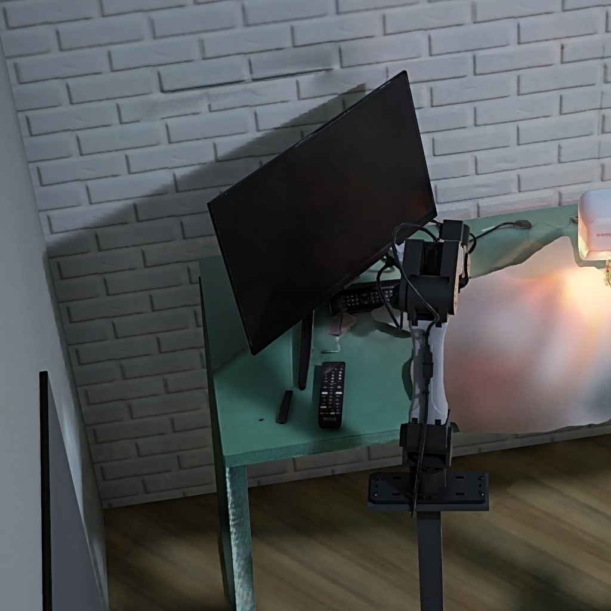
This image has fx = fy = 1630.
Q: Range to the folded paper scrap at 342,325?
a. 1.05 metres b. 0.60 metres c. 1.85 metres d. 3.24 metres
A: d
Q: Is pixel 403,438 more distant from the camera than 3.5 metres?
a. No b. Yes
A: a
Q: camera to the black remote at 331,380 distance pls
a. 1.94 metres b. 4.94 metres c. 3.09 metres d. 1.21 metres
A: c
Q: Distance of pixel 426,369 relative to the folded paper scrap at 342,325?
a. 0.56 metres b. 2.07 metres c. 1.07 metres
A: a
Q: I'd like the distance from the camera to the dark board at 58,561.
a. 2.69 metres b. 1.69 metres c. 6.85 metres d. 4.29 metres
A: a
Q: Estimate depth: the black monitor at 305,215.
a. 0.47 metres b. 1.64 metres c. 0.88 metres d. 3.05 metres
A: d
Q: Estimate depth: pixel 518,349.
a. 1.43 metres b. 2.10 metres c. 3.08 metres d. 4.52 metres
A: c
